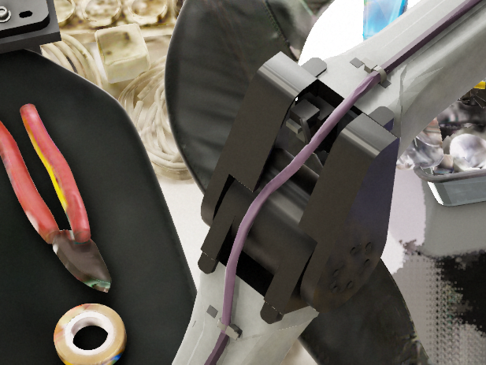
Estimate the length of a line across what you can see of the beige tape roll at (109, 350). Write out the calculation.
Physical span ≈ 5.1 cm
Edges: (54, 334), (126, 334)
Span in pixels = 126 − 54 = 72 px
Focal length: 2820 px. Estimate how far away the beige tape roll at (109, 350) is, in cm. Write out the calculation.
Depth = focal length × physical span / span in pixels = 2820 × 5.1 / 72 = 199.7 cm
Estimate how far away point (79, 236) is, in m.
2.04
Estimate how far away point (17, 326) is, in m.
2.02
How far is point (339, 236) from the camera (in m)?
1.58
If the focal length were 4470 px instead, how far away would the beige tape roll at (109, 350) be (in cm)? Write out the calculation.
Depth = focal length × physical span / span in pixels = 4470 × 5.1 / 72 = 316.6 cm
